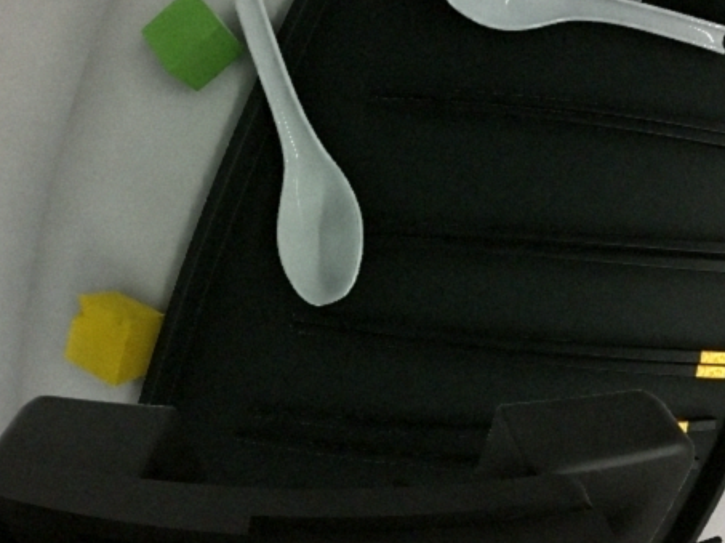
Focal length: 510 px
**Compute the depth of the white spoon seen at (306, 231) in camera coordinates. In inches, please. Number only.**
9.2

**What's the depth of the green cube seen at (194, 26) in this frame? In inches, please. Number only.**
8.5

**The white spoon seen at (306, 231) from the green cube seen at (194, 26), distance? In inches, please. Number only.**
4.4

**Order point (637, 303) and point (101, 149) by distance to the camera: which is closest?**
point (637, 303)

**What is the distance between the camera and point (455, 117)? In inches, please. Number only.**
9.0

